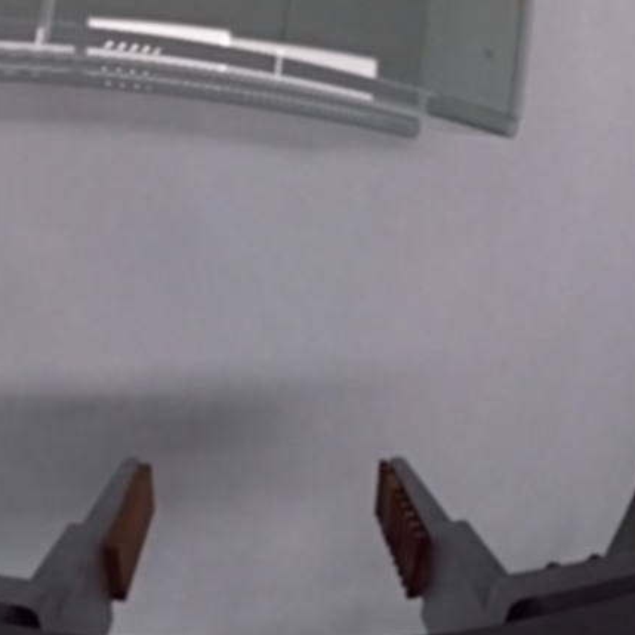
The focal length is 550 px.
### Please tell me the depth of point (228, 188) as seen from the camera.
15.8 centimeters

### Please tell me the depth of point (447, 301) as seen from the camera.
20.7 centimeters

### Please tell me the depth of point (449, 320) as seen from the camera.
21.0 centimeters

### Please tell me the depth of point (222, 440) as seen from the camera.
18.5 centimeters

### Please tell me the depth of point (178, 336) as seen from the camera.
16.6 centimeters

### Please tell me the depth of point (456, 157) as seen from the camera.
18.9 centimeters

